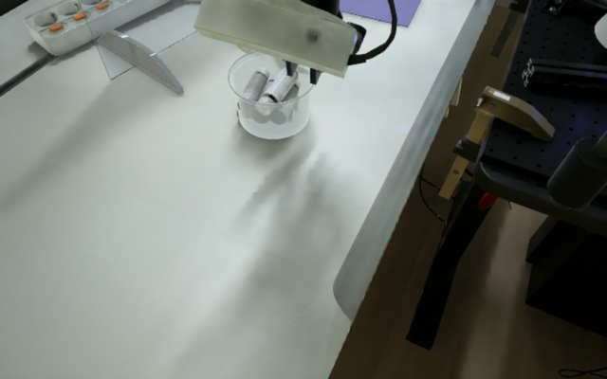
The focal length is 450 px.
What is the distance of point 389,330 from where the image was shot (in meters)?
1.203

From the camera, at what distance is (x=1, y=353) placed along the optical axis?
431 millimetres

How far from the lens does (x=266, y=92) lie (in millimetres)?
581

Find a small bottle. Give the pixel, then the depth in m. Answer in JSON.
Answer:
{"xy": [280, 90], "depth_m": 0.587}

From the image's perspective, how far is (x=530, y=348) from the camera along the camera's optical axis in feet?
3.890

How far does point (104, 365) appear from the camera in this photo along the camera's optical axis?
42.8cm

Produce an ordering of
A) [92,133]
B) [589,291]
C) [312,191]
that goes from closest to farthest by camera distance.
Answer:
[312,191]
[92,133]
[589,291]

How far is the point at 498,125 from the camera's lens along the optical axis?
617 mm

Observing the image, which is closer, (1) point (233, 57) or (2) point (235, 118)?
(2) point (235, 118)

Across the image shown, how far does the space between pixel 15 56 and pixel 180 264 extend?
0.488m

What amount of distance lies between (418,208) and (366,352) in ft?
1.671

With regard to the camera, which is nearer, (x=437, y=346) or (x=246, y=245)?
(x=246, y=245)

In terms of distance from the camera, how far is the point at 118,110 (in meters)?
0.648

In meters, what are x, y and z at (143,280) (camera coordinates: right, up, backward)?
(-0.171, -0.098, -0.484)

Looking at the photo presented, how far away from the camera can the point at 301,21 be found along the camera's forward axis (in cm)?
36.3

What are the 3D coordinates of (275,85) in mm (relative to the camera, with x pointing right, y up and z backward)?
(-36, 135, -587)

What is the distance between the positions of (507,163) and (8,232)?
60.6 centimetres

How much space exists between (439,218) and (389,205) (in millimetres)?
902
